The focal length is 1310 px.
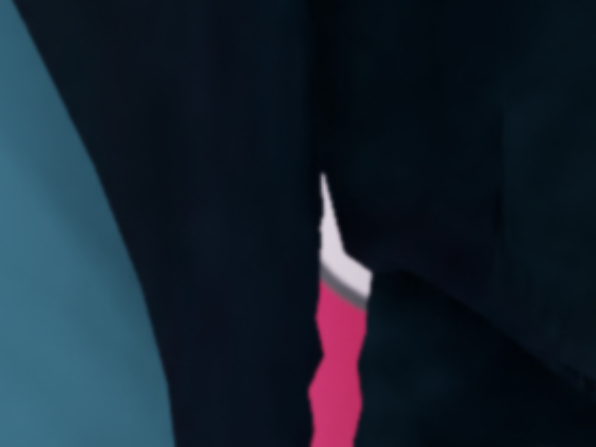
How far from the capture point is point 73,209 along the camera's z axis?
0.080 m

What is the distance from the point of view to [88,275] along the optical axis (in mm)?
83

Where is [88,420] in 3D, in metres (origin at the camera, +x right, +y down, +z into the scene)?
(-0.015, 0.014, 0.095)

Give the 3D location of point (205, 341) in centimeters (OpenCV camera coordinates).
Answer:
(-1.1, 1.4, 15.3)

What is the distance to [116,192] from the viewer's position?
0.081 metres

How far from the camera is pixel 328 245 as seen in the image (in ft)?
0.980

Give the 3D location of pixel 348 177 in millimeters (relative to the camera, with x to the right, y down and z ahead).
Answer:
(9, -9, 248)

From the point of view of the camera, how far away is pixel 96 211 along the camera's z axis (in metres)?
0.079

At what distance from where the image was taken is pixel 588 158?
18.7 centimetres

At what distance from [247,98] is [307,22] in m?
0.085

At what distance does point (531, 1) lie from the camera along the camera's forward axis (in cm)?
20.8

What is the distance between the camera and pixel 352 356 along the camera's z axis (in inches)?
10.94

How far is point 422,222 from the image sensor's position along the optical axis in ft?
0.763

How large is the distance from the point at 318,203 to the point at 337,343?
0.041m

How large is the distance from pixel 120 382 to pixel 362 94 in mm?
163
